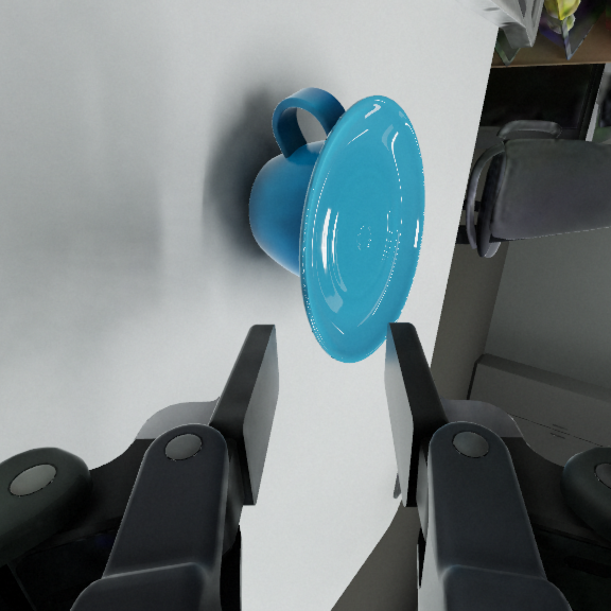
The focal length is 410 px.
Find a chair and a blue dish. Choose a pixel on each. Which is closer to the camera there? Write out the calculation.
Chair: at (557, 201), depth ≈ 145.0 cm
Blue dish: at (373, 198), depth ≈ 16.2 cm
Comparison: 16.2 < 145.0
Answer: blue dish
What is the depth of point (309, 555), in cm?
30.0
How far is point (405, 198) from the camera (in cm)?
18.7
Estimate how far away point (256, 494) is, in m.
0.079
